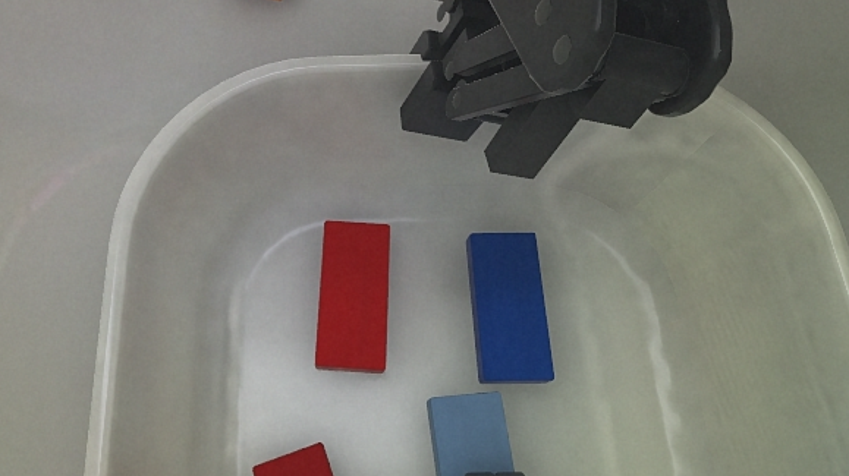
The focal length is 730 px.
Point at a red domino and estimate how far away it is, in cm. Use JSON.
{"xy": [357, 255], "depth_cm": 21.1}
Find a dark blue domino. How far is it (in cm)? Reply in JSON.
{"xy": [500, 292], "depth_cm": 20.7}
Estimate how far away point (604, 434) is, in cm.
20.0
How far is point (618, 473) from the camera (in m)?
0.196
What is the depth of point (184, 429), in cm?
18.5
